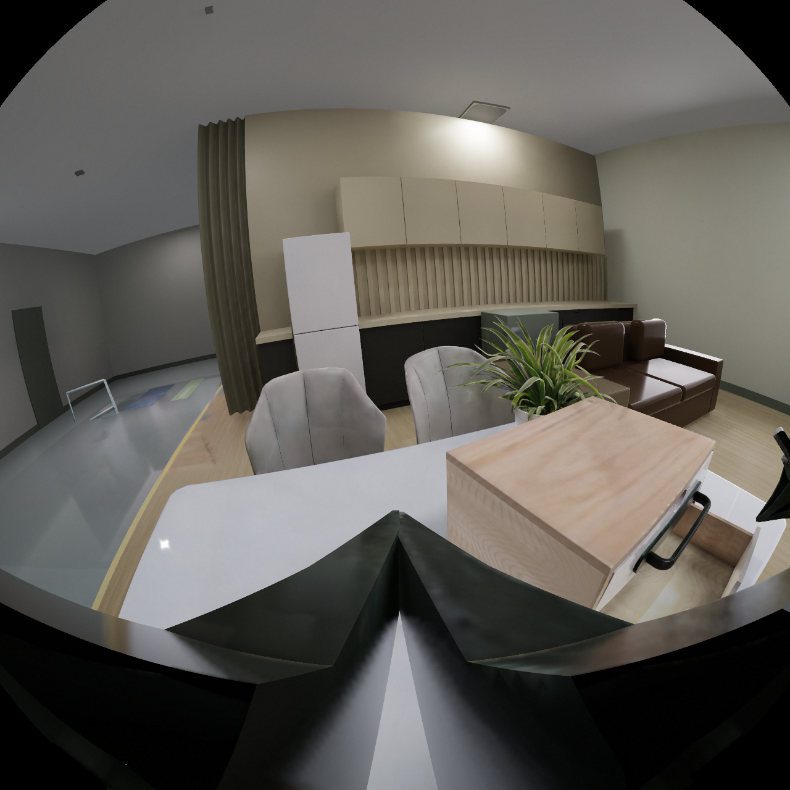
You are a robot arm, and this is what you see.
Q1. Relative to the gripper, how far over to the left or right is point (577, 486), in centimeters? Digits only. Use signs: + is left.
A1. -20.2

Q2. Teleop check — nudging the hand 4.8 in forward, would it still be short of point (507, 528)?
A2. Yes.

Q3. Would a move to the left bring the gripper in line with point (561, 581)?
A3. No.

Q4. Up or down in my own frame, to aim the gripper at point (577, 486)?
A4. down

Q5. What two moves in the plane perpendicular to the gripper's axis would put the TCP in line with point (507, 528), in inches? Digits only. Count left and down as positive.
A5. (-4.9, 5.4)

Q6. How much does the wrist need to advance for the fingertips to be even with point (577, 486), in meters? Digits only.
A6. 0.244

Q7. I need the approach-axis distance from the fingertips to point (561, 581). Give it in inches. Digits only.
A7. 7.1

